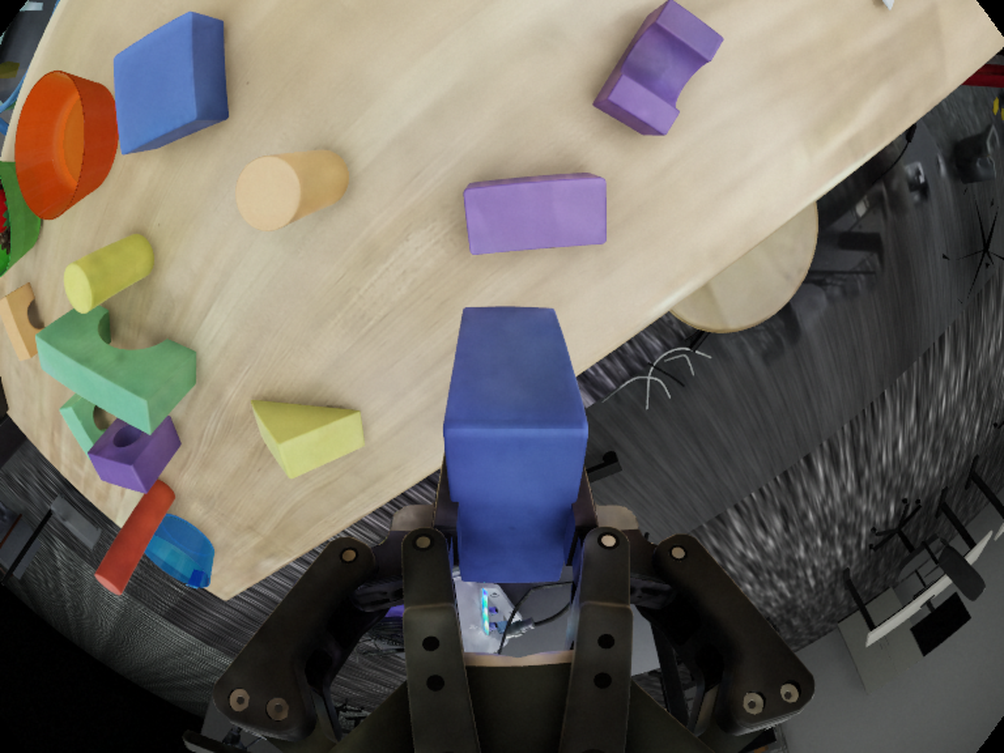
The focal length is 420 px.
1. wondering how long the blue block at column 507, row 428 is
[A] 0.030 meters
[B] 0.188 meters
[C] 0.055 meters
[D] 0.102 meters
D
2. The blue block at column 507, row 428 less wide than 0.08 meters?
[A] Yes
[B] No
A
3. Can you tell how far the green arch at column 126, row 383 is from the camera?
[A] 0.110 meters
[B] 0.462 meters
[C] 0.226 meters
C
4. Measure the straight-line distance from the yellow triangle block at column 300, row 443 to the green arch at column 126, row 383.
[A] 0.153 meters
[B] 0.088 meters
A
